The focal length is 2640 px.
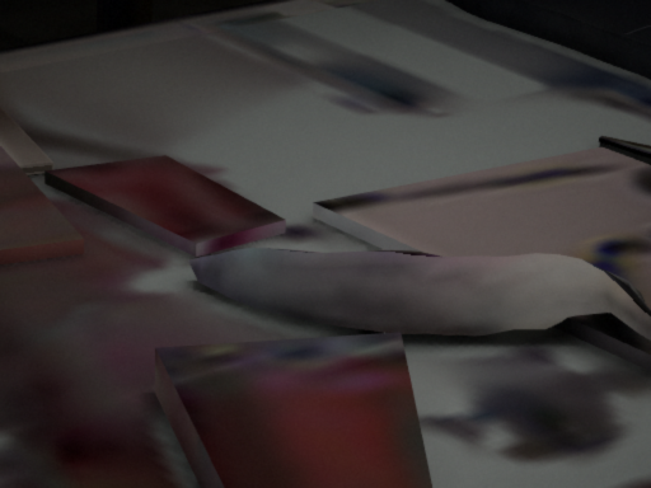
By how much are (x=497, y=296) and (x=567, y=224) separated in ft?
0.494

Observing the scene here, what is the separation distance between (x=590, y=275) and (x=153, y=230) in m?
0.247

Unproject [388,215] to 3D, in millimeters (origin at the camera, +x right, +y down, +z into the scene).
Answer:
(33, -15, 1384)

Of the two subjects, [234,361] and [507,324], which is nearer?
[234,361]

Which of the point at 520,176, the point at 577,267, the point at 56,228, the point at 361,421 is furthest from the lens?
the point at 520,176

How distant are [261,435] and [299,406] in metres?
0.034

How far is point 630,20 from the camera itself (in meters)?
1.690

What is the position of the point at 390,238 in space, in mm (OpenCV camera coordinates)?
(34, -3, 1354)

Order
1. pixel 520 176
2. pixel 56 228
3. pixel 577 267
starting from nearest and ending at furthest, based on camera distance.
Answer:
pixel 577 267 < pixel 56 228 < pixel 520 176

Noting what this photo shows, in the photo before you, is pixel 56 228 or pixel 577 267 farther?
pixel 56 228

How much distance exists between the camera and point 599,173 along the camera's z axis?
145.4 cm

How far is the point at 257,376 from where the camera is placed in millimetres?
1158

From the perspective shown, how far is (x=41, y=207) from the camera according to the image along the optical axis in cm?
137.7

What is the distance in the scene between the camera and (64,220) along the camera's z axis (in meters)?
1.361

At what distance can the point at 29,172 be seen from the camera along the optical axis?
56.75 inches

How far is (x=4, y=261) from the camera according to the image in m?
1.324

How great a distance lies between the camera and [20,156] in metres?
1.450

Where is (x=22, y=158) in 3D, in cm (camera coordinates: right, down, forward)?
(-16.6, -4.7, 144.8)

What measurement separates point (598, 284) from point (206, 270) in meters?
0.195

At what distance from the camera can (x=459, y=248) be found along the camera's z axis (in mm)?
1344

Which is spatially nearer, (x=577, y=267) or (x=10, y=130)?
(x=577, y=267)

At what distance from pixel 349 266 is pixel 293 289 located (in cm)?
3.5
